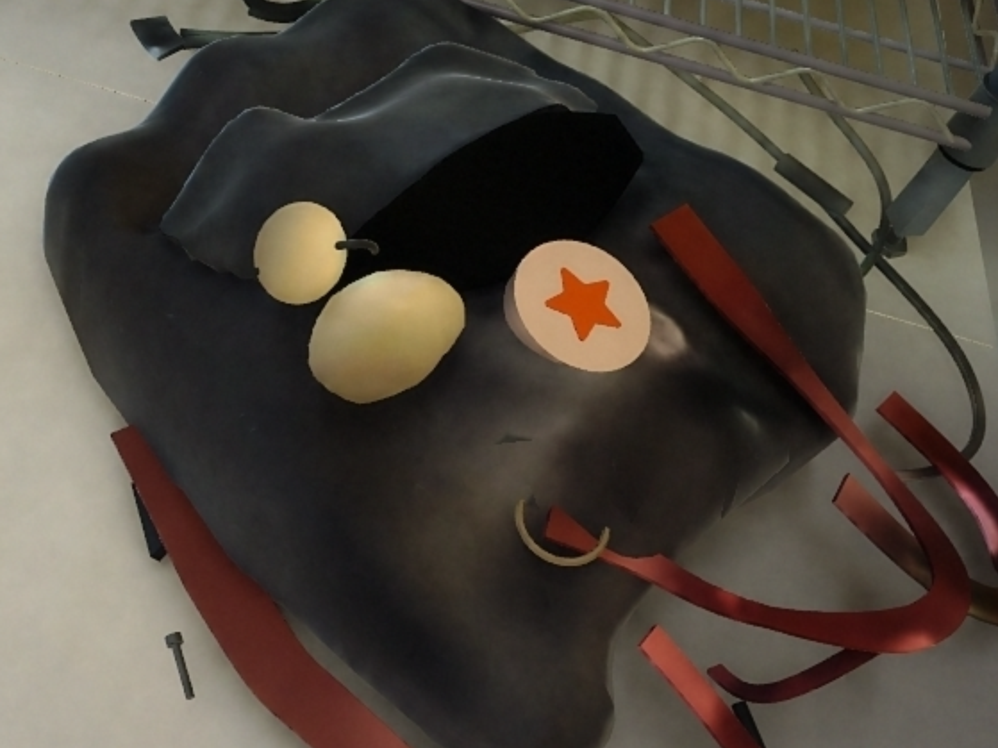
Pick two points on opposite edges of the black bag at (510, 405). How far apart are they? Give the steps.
Actual span: about 32.1 cm
Edges: (213, 635), (787, 192)
Apparent span = sqrt((787 - 213)^2 + (635 - 192)^2) = 725 px
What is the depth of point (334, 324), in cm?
36.4
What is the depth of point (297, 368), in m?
0.411
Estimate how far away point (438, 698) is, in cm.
38.9
